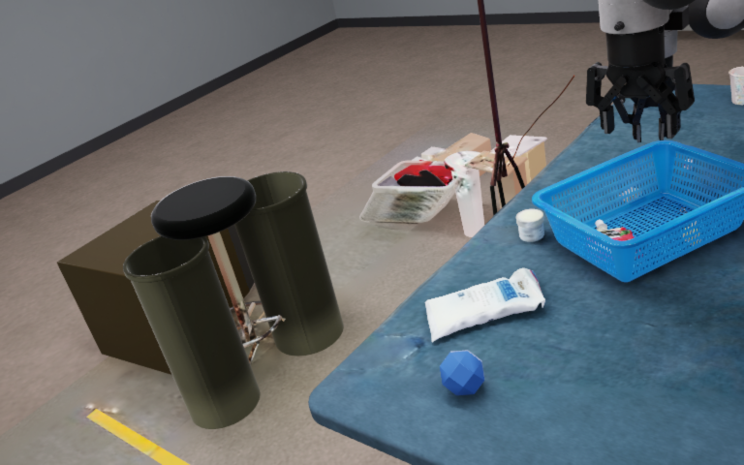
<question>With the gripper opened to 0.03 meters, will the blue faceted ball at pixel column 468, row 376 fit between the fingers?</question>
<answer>Nope.</answer>
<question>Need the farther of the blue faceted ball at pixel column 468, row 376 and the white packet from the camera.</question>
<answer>The white packet.</answer>
